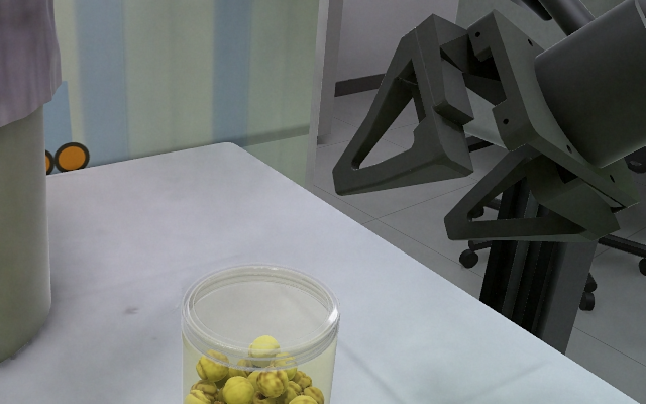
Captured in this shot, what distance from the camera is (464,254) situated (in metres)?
2.19

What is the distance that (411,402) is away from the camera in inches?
21.49

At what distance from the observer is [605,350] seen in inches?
73.93

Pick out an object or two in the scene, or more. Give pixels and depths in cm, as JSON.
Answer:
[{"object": "clear plastic container", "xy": [291, 302], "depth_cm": 44.2}]

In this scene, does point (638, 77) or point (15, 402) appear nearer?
point (638, 77)

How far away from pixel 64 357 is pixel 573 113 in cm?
44.2

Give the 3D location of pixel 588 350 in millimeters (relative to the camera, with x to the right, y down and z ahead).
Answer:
(706, 395, 1872)

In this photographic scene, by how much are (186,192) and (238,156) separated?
0.13m

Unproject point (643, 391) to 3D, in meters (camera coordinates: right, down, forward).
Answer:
(0.792, 0.467, 1.741)

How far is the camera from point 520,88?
273 mm

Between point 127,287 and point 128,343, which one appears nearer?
point 128,343

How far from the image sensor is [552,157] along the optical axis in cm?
27.9

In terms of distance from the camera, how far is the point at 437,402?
549 millimetres

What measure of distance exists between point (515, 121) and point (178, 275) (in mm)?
474

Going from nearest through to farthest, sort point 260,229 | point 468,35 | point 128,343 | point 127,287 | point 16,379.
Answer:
point 468,35
point 16,379
point 128,343
point 127,287
point 260,229

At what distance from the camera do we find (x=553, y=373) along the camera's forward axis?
1.947 feet

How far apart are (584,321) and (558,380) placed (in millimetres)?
1524

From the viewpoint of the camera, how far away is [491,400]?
0.56m
